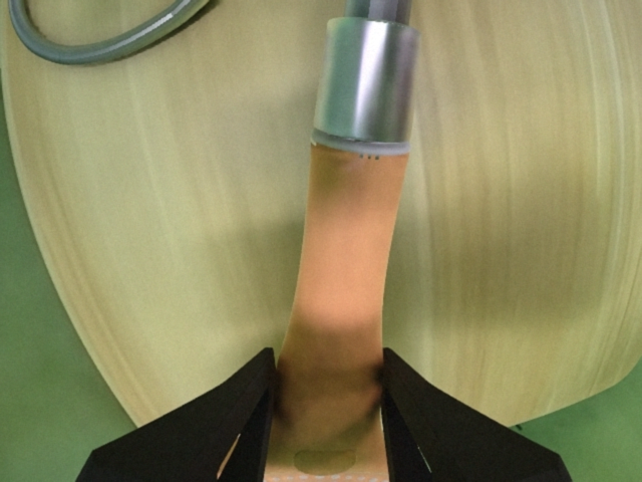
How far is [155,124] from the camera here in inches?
7.12

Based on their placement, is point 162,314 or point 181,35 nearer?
point 181,35

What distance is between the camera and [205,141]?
0.18 meters

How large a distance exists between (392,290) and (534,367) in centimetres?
17.0

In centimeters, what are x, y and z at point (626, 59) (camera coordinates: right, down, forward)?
(23.3, -13.8, 14.0)

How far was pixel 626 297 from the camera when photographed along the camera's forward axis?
0.686 feet

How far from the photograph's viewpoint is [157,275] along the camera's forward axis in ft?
0.72

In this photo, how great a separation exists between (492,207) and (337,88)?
16.8cm

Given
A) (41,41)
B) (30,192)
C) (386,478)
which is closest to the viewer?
(386,478)

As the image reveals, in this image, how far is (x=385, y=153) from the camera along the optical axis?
0.07 m

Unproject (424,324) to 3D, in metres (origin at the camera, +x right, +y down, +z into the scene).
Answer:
(0.076, 0.061, 0.223)

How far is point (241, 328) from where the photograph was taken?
23.2 cm

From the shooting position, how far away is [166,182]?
19.5 cm

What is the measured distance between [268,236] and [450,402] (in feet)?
0.52

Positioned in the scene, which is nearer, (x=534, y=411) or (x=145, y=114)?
(x=145, y=114)

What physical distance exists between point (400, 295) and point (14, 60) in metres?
0.38

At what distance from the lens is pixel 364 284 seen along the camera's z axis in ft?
0.27
